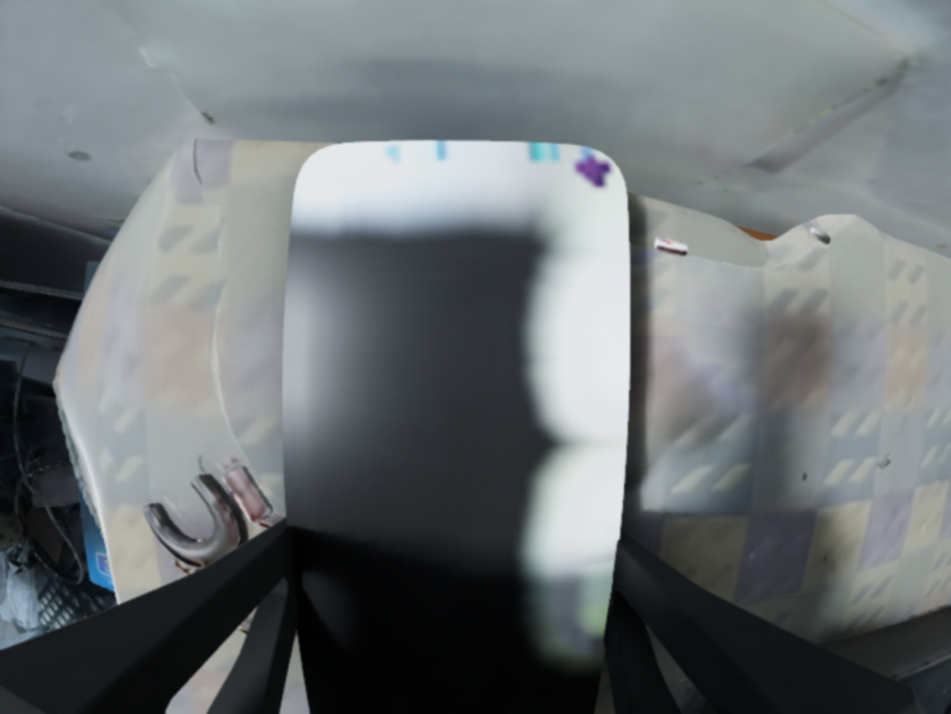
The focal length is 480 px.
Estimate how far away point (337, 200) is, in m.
0.091
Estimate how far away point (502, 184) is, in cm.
9.1
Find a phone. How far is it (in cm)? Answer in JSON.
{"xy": [466, 456], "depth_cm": 9.2}
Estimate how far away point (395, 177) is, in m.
0.091
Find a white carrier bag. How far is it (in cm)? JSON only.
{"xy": [19, 588], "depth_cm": 35.6}
